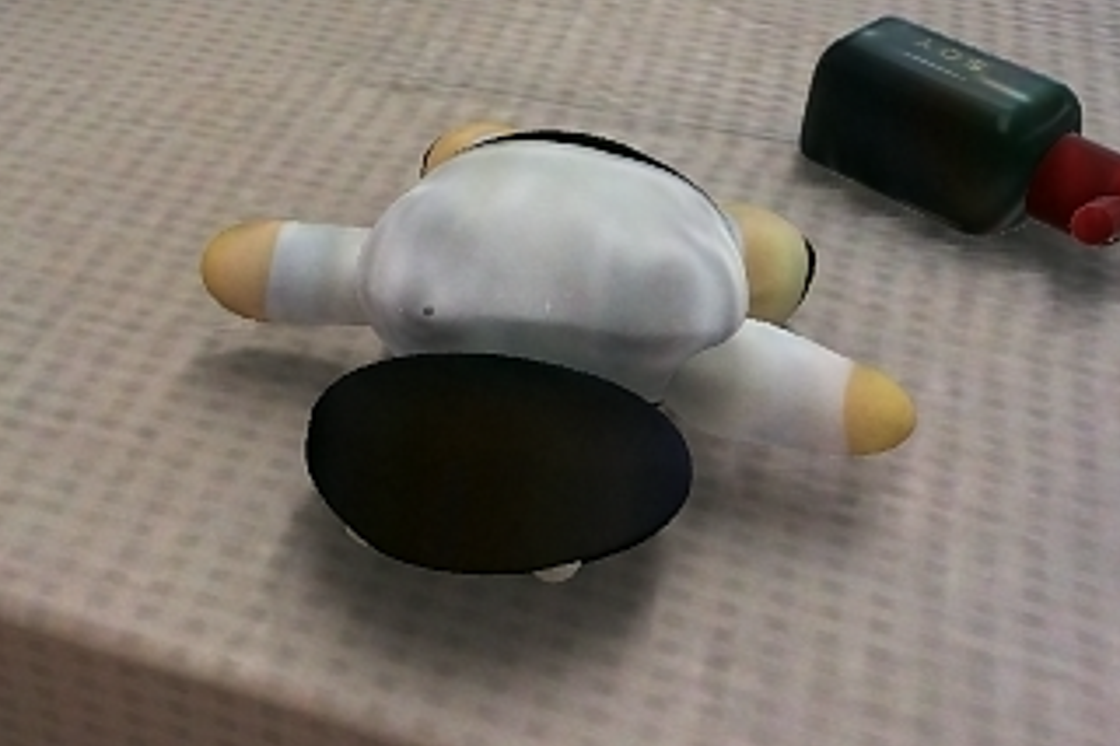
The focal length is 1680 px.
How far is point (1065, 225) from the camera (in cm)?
48.3
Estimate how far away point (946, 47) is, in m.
0.511
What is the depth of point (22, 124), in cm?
55.2
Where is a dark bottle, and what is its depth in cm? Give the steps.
Position in the image: (925, 148)
Opposite edges: (815, 67), (1035, 169)
Span in the image = √((1035 − 815)² + (169 − 67)²) = 242 px
Actual span ≈ 7.1 cm
Distance = focal length × actual span ÷ span in the image = 1680 × 7.1 ÷ 242 = 49.3 cm
